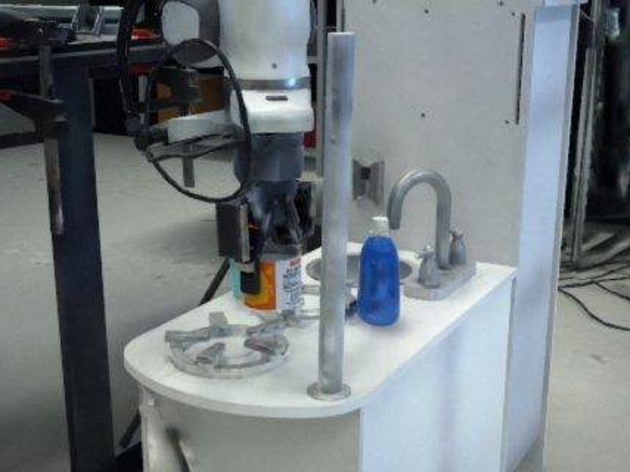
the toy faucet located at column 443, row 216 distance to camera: 125 cm
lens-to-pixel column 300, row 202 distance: 104 cm
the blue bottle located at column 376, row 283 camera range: 110 cm
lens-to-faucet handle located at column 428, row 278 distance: 122 cm
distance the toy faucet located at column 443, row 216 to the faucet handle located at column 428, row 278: 9 cm
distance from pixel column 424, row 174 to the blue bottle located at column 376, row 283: 19 cm
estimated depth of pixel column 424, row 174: 122 cm
